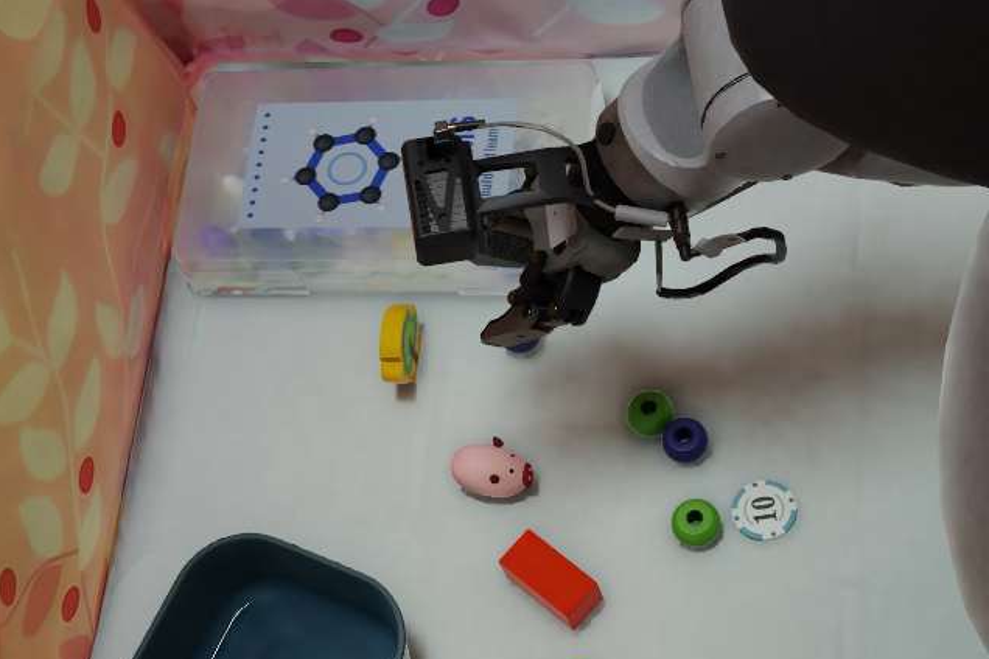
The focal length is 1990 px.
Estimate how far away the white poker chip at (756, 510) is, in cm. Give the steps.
Physical size ~ 4.2 cm
Edge pixels: (730, 510), (797, 510)
Apparent size = 797 - 730 = 67 px
Depth = focal length * physical size / apparent size = 1990 * 4.2 / 67 = 124.7 cm
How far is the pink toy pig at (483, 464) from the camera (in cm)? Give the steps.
Physical size ~ 4.7 cm
Edge pixels: (463, 447), (517, 493)
Apparent size = sqrt((517 - 463)**2 + (493 - 447)**2) = 71 px
Depth = focal length * physical size / apparent size = 1990 * 4.7 / 71 = 131.7 cm
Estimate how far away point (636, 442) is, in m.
1.312
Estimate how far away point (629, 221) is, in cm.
105.3
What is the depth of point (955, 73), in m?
0.439
